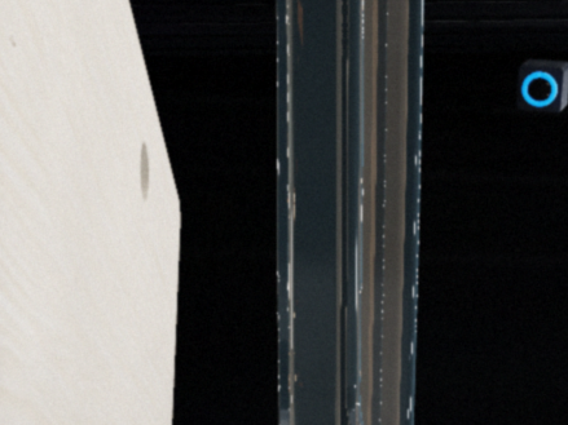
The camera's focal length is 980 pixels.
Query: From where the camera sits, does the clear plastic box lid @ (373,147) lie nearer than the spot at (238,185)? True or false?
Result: true
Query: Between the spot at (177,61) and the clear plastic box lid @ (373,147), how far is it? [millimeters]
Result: 1950 mm
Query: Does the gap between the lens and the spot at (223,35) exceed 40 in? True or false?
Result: true
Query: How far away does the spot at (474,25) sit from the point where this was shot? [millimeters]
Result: 1712 mm
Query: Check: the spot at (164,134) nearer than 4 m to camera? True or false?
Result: true
